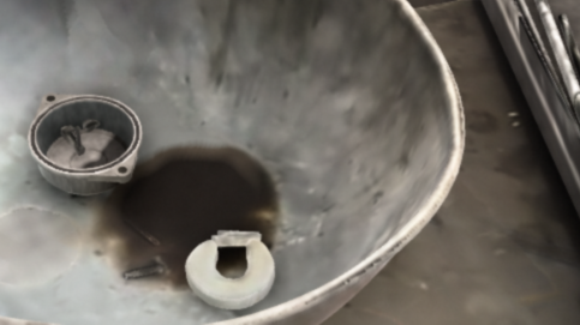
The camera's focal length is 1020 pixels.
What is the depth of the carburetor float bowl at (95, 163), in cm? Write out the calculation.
Real size ≈ 5.5 cm
Opposite edges: (27, 136), (137, 152)
Size in the image = √((137 - 27)² + (152 - 136)²) = 111 px
Distance = focal length · real size / size in the image = 1020 · 5.5 / 111 = 50.5 cm
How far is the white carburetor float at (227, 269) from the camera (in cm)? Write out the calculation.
Real size ≈ 4.0 cm
Opposite edges: (186, 269), (274, 269)
Size in the image = 274 - 186 = 88 px
Distance = focal length · real size / size in the image = 1020 · 4.0 / 88 = 46.4 cm
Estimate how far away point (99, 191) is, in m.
0.502
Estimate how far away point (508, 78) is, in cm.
60.5
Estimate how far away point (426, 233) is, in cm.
50.6
